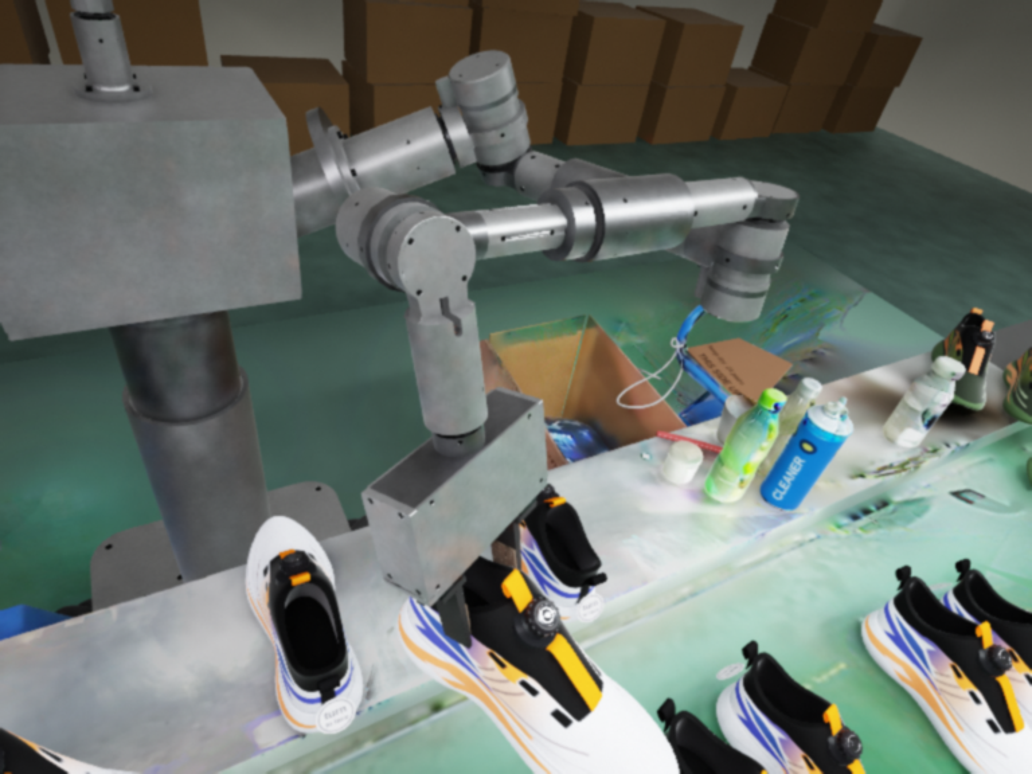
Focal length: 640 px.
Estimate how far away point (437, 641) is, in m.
0.54
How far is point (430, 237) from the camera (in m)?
0.36
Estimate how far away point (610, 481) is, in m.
1.00
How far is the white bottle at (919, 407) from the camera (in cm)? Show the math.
True size ≈ 18.0 cm
Edges: (893, 444), (955, 360)
Apparent size = √((955 - 893)² + (444 - 360)²) = 104 px
Distance = focal length · true size / apparent size = 640 · 18.0 / 104 = 110.8 cm
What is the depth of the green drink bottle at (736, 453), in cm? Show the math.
True size ≈ 5.5 cm
Edges: (723, 446), (757, 465)
Apparent size = √((757 - 723)² + (465 - 446)²) = 39 px
Distance = focal length · true size / apparent size = 640 · 5.5 / 39 = 90.3 cm
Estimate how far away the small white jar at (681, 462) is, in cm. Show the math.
True size ≈ 6.6 cm
Edges: (672, 480), (691, 443)
Apparent size = √((691 - 672)² + (480 - 443)²) = 42 px
Distance = focal length · true size / apparent size = 640 · 6.6 / 42 = 100.6 cm
